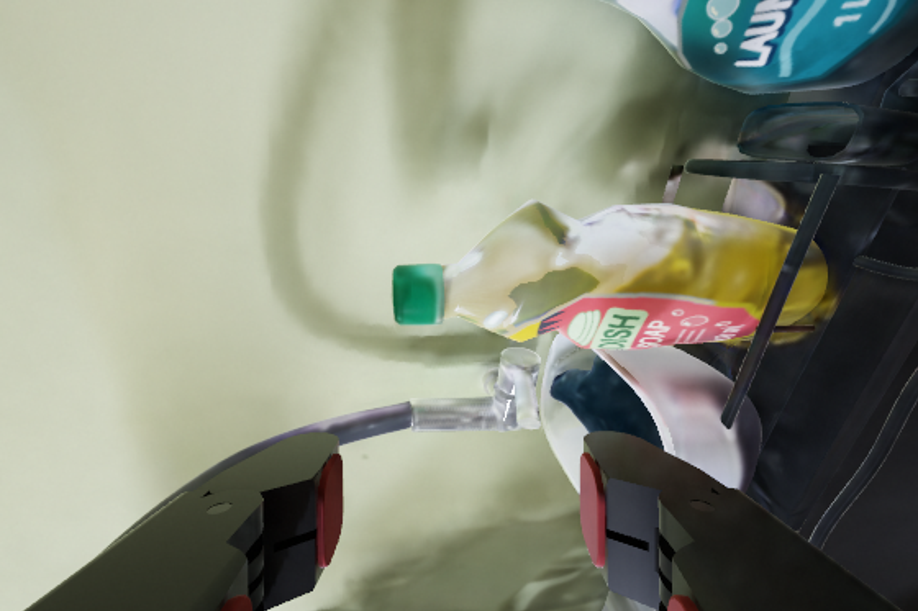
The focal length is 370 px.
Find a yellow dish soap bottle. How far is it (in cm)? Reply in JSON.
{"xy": [692, 285], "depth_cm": 18.5}
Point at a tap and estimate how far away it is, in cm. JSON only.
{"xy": [520, 377], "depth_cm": 25.2}
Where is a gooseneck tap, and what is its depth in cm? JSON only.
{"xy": [500, 415], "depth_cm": 27.7}
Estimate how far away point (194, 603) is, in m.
0.070
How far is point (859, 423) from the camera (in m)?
0.234
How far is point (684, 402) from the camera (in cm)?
21.2
